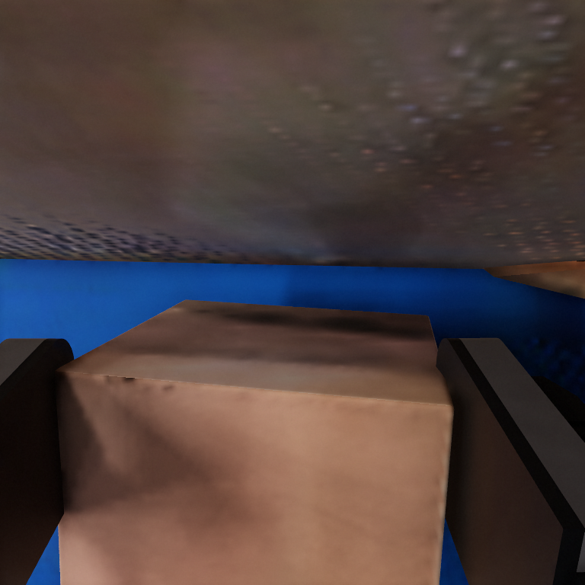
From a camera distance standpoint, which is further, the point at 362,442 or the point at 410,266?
the point at 410,266

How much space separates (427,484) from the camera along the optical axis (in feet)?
0.222

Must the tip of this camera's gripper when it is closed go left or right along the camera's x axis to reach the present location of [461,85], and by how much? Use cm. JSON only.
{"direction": "right", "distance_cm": 2.5}

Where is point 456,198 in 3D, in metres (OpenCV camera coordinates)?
(0.028, -0.016, 0.101)

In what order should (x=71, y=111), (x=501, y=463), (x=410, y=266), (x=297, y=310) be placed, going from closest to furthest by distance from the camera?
(x=501, y=463) < (x=71, y=111) < (x=297, y=310) < (x=410, y=266)

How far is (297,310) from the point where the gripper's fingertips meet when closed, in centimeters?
3.8

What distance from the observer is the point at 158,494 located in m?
0.074

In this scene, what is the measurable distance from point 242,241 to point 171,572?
7.1cm

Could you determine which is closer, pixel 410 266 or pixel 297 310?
pixel 297 310

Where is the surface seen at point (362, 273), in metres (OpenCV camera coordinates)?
(0.017, -0.005, 0.144)

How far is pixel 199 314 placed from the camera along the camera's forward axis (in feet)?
0.349

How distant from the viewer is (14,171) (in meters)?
0.098

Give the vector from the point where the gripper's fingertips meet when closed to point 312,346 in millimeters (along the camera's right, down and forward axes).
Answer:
(8, -8, 10)

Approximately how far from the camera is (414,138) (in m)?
0.081

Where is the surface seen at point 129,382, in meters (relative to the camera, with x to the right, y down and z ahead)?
(-0.020, 0.011, 0.072)

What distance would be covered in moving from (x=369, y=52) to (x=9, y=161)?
2.43 inches

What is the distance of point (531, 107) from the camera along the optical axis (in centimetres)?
7.2

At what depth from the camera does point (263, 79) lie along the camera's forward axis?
69 mm

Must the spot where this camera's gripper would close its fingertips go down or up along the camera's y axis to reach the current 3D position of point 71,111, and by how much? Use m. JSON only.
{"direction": "up", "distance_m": 0.040}

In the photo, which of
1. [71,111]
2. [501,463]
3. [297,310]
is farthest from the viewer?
[297,310]

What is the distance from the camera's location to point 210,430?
0.233 ft

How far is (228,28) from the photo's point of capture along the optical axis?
0.199ft

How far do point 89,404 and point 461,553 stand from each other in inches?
1.87

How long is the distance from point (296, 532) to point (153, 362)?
0.028 meters

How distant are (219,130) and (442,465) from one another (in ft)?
0.170

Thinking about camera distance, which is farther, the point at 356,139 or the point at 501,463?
the point at 356,139

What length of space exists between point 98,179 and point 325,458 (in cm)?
6.1
